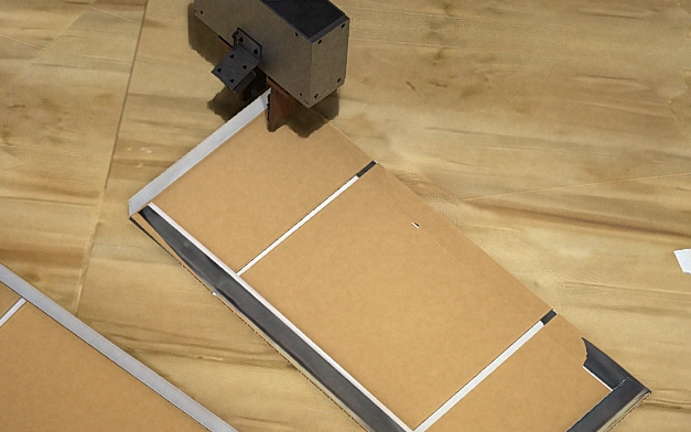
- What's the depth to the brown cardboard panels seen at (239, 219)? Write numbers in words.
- Eight feet.
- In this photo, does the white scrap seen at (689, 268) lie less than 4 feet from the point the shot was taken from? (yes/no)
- No.
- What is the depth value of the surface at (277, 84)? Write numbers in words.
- Eight feet.
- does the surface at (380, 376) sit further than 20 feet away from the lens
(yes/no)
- No.
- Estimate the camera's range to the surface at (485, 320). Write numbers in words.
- Eight feet.
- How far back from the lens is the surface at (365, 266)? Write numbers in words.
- Eight feet.
